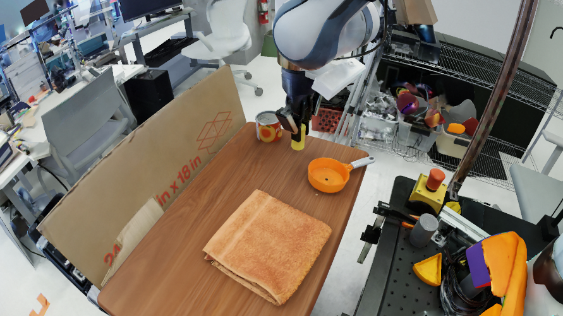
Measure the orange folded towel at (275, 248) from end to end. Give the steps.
True size ≈ 16.9 cm
Edge pixels: (226, 219), (309, 269)
Apparent size = √((309 - 226)² + (269 - 219)²) = 97 px
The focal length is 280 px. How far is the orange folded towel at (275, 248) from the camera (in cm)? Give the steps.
Distance = focal length · true size / apparent size = 280 · 16.9 / 97 = 48.8 cm
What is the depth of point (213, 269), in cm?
47.1
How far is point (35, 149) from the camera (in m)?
0.908
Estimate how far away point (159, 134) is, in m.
0.557
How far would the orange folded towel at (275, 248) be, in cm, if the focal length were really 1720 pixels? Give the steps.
Distance = focal length · true size / apparent size = 1720 · 16.9 / 97 = 299.7 cm
